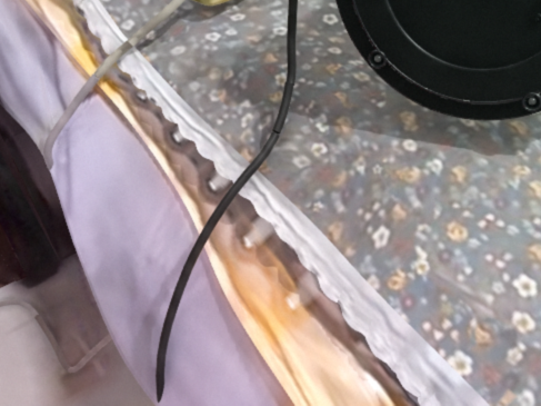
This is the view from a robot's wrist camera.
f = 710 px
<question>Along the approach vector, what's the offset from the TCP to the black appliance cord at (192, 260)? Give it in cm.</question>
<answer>34.5 cm</answer>
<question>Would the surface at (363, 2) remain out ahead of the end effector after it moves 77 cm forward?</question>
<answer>no</answer>
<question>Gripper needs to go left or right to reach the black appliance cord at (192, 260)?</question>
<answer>left</answer>
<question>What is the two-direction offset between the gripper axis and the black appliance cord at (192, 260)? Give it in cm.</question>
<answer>left by 9.7 cm and down by 11.7 cm</answer>
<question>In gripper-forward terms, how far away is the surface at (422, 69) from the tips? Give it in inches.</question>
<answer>13.8 in</answer>
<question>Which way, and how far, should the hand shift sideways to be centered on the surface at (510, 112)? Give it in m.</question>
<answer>right by 0.107 m</answer>
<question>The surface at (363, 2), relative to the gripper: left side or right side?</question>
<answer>right</answer>
